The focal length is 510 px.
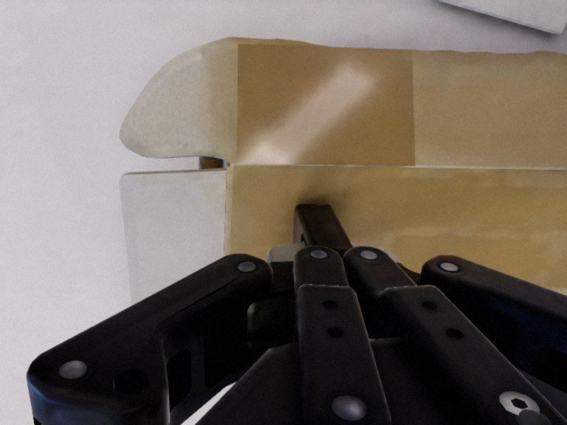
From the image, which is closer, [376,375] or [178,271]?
[376,375]

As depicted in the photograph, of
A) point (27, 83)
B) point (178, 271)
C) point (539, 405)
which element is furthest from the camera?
point (27, 83)

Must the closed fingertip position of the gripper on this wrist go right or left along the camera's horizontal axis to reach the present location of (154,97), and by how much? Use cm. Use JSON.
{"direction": "left", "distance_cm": 5.2}

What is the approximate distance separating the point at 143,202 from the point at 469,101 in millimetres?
113

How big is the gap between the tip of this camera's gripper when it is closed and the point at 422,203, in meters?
0.04

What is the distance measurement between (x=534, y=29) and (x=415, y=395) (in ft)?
0.70

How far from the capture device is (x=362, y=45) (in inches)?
9.19

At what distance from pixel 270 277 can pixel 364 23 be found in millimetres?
155

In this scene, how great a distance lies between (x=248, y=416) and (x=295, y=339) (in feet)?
0.09

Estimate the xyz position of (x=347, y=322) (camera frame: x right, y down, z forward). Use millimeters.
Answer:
(11, 20, 93)

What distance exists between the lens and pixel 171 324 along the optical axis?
96 millimetres

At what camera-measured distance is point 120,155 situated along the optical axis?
0.24 m

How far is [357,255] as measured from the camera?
0.420 feet

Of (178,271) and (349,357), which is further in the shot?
(178,271)

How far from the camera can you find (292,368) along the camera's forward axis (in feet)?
0.29

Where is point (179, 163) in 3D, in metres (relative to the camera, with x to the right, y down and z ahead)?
(-0.050, -0.024, 0.242)

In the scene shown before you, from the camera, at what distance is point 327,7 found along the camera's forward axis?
22.6cm

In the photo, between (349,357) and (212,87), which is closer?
(349,357)

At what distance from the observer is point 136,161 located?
0.787 ft

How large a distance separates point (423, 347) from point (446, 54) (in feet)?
0.38

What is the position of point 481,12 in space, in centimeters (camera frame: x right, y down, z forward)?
(8.7, -8.8, 23.2)

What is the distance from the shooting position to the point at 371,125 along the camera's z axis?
0.541 ft

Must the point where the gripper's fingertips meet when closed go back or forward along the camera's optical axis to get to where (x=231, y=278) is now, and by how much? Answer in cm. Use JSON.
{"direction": "back", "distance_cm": 6.0}

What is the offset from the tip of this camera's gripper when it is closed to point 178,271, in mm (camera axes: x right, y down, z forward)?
(-48, 16, 14)

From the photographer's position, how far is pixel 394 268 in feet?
0.40

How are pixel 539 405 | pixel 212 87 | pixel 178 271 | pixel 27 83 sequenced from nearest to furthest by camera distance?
pixel 539 405 → pixel 212 87 → pixel 178 271 → pixel 27 83

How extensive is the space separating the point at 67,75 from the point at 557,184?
0.657 feet
